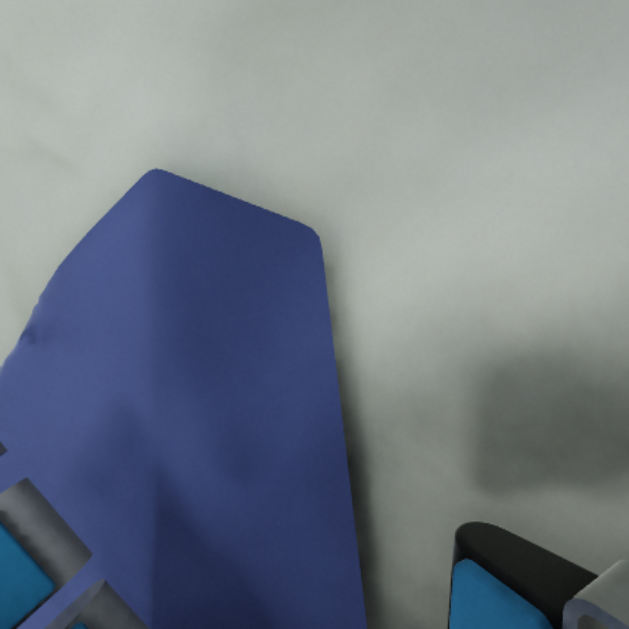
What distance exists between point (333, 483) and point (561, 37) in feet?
0.461

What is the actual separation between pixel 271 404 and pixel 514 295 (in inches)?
3.22

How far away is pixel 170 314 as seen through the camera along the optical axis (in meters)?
0.130

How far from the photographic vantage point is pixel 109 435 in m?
0.145

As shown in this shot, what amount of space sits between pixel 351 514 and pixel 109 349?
0.383ft

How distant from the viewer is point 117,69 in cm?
16.1

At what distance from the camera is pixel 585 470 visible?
8.0cm

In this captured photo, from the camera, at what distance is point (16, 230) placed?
193 mm

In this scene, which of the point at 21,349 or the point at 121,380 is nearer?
the point at 121,380

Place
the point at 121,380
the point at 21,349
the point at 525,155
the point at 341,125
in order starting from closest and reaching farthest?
the point at 525,155 < the point at 341,125 < the point at 121,380 < the point at 21,349

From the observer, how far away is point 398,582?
0.100 metres

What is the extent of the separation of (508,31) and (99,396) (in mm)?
194

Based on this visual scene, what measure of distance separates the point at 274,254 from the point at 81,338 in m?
0.103

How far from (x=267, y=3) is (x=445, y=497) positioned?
18.0cm

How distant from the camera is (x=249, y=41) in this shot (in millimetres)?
130

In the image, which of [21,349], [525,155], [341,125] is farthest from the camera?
[21,349]

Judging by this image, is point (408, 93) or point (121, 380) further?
point (121, 380)

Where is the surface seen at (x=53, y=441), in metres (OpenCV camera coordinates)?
(-0.120, 0.061, 0.161)

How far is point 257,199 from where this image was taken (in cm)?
12.8

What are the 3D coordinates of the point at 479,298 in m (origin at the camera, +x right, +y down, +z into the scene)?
(0.049, -0.004, 0.093)

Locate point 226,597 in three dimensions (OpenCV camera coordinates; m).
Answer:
(-0.031, 0.104, 0.118)

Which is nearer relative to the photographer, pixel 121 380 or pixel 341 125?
pixel 341 125

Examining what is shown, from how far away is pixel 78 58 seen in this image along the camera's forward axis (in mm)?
172
